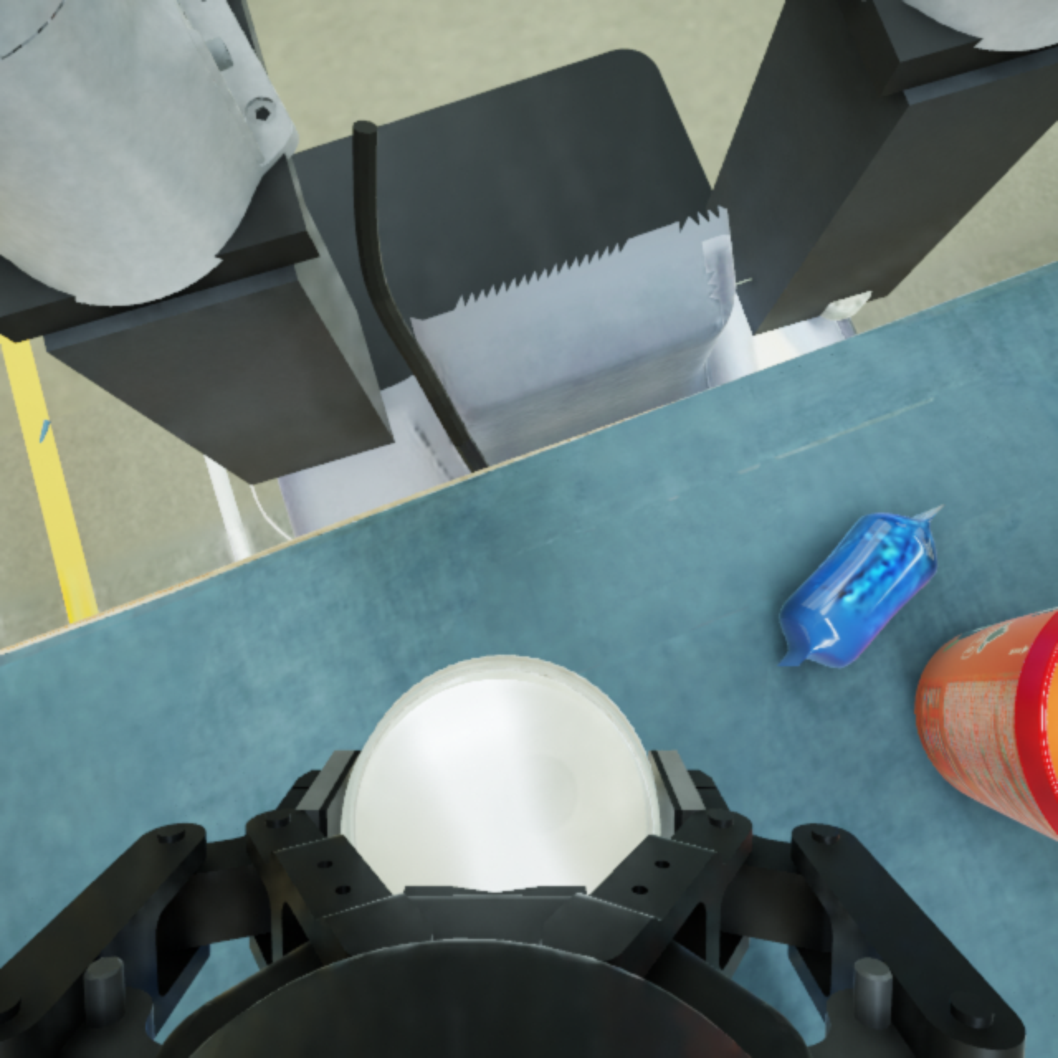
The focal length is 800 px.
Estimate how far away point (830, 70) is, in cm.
52.0
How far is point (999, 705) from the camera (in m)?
0.311
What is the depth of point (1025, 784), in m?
0.297
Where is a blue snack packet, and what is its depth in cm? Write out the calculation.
Position in the image: (891, 559)
Edges: (785, 666), (932, 509)
Size in pixels = √((932 - 785)² + (666 - 509)²) = 215 px
Real size ≈ 10.5 cm
Distance from the camera = focal length × real size / size in pixels = 800 × 10.5 / 215 = 39.1 cm
